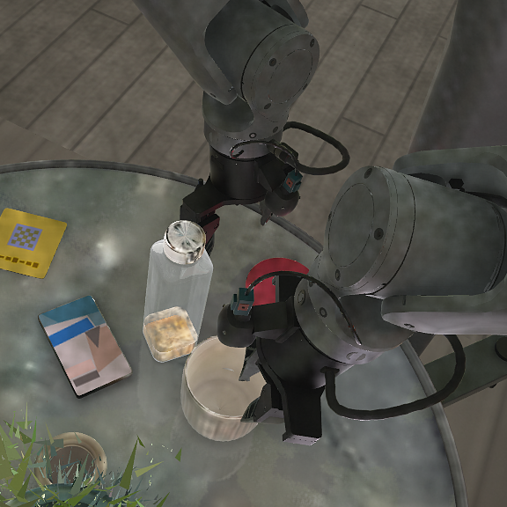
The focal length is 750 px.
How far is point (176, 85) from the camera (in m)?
2.140
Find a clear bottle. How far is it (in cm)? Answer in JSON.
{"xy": [169, 322], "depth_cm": 72.6}
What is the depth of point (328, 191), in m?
1.969
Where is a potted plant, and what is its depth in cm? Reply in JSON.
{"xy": [77, 490], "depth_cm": 60.1}
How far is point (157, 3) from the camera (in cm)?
57.8
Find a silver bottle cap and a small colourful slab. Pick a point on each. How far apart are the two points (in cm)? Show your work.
Silver bottle cap: pixel (187, 239), depth ≈ 65.8 cm
Small colourful slab: pixel (100, 356), depth ≈ 78.7 cm
Difference in the image plane ≈ 15.3 cm
Depth difference = 78.7 − 65.8 = 12.9 cm
Distance = √(difference in the image plane² + depth difference²) = √(15.3² + 12.9²) = 20.0 cm
